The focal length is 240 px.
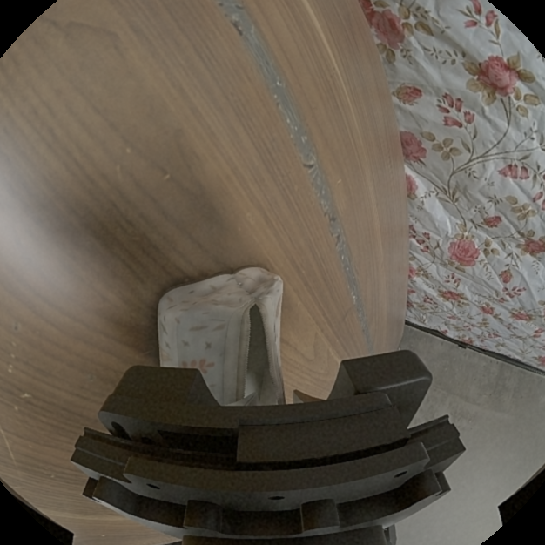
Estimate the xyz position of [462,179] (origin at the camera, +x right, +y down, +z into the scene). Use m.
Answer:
(0.327, -0.158, 0.294)

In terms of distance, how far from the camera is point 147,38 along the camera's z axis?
0.060 meters

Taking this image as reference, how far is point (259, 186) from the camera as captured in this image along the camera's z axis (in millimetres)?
137

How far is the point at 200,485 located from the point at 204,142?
0.414 feet

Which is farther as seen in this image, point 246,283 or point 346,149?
point 346,149

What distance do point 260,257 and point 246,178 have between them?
0.051 meters

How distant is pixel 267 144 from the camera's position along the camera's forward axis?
0.432ft

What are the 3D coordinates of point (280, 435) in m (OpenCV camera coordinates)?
(0.001, 0.027, 0.033)

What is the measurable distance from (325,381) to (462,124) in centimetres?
43.2

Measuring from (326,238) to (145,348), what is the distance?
167 millimetres

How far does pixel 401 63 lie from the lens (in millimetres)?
209

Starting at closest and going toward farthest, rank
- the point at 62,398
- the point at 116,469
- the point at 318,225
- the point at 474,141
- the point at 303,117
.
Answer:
the point at 116,469 → the point at 62,398 → the point at 303,117 → the point at 318,225 → the point at 474,141

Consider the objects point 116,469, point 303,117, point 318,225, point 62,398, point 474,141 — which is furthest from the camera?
point 474,141

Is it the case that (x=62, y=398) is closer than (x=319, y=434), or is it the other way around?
(x=319, y=434)

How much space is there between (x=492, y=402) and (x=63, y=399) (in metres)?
1.187

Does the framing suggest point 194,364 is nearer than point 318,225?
Yes

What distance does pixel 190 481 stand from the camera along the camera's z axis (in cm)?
2.4

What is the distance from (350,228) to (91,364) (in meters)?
0.247

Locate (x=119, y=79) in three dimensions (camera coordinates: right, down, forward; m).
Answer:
(-0.065, -0.081, 0.062)

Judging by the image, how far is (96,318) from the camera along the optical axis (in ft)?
0.279

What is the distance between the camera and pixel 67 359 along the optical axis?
7.6 cm

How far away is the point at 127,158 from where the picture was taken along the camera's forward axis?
0.079m

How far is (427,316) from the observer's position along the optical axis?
73.6 centimetres
